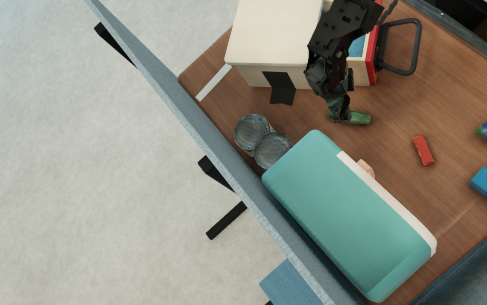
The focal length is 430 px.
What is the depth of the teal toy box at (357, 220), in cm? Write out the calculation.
Physical span ~ 21.7 cm
Edges: (291, 148), (409, 277)
Span in the image = sqrt((409 - 291)**2 + (277 - 148)**2) = 175 px
Depth = focal length * physical span / span in the image = 430 * 21.7 / 175 = 53.3 cm
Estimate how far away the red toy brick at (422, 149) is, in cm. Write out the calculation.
Physical span ~ 4.8 cm
Edges: (417, 136), (429, 165)
Span in the image = sqrt((429 - 417)**2 + (165 - 136)**2) = 31 px
Depth = focal length * physical span / span in the image = 430 * 4.8 / 31 = 66.6 cm
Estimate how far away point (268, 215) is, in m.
0.46
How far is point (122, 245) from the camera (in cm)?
160.2
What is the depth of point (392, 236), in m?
0.51
